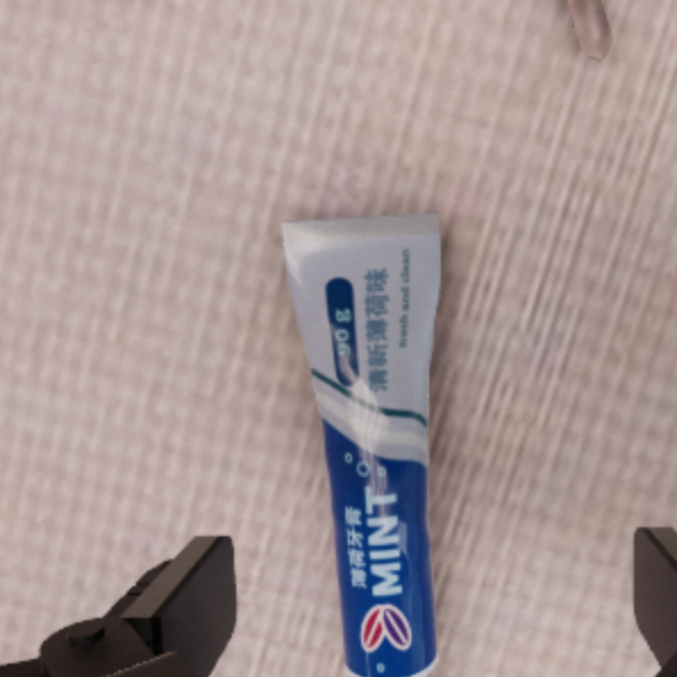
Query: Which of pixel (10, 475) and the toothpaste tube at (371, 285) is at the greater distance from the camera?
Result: Pixel (10, 475).
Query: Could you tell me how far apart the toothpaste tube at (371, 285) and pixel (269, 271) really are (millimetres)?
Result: 46 mm.
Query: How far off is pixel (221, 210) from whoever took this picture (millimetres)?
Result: 257 mm.
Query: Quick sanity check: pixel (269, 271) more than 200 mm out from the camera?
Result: Yes.
